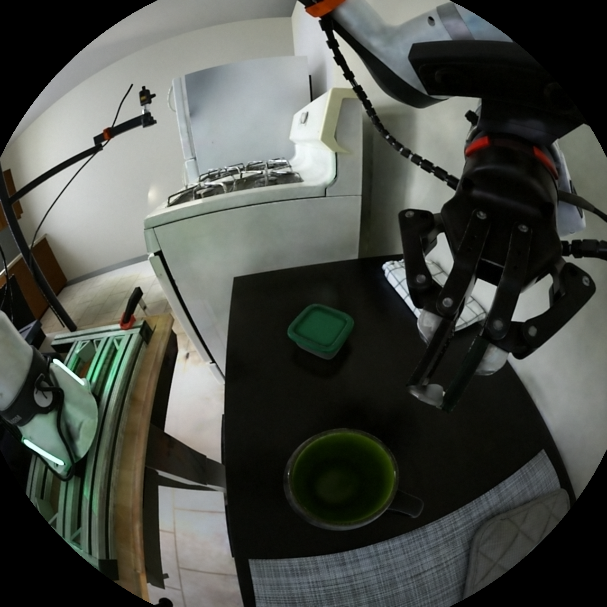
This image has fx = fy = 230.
Not the pixel distance, the real one: how far is the green square container located at 314,324 from the point at 473,179? approx 30.5 cm
Is it the case that the point at 408,383 is closer to the camera than the point at 344,357? (Y/N) Y.
Which is closer to the camera if you compare the green square container located at 314,324 and the point at 348,262? The green square container located at 314,324 is in front.
What is the distance between the camera and the mug located at 335,479? About 21.7 cm from the camera.
